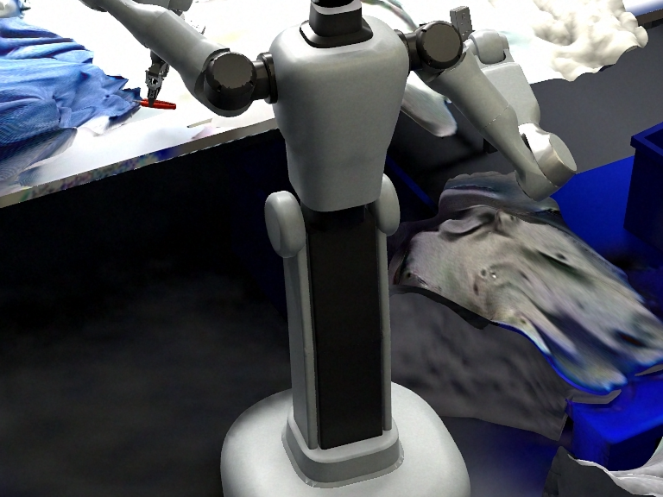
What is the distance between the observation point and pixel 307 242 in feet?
10.702

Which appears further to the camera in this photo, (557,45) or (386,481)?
(557,45)

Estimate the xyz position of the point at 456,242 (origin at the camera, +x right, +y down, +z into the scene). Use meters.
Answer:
(0.319, -0.017, 3.912)

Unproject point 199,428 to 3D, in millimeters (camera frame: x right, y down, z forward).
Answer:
(-350, 479, 4070)

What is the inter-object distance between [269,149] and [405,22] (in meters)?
0.744

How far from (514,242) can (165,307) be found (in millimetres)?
1111

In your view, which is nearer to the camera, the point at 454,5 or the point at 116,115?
the point at 116,115

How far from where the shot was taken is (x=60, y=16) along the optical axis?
4.047 m

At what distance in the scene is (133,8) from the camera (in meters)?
3.037

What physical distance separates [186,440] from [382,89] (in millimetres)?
1401

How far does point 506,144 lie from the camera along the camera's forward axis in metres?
3.147

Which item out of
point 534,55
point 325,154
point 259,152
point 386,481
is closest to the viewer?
point 325,154

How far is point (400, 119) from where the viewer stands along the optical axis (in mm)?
5247

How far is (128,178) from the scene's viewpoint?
4.965 m

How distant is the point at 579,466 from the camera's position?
325.7 cm

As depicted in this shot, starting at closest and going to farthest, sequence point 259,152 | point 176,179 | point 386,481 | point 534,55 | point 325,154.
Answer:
1. point 325,154
2. point 386,481
3. point 534,55
4. point 259,152
5. point 176,179

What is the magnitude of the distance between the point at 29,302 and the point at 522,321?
1496 mm

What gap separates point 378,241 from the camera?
130.83 inches

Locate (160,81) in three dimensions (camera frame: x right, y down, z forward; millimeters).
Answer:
(-396, -386, 3530)

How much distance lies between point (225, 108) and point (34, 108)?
0.705 metres

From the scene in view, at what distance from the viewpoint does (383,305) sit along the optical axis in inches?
133.76

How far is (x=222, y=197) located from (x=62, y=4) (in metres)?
1.000
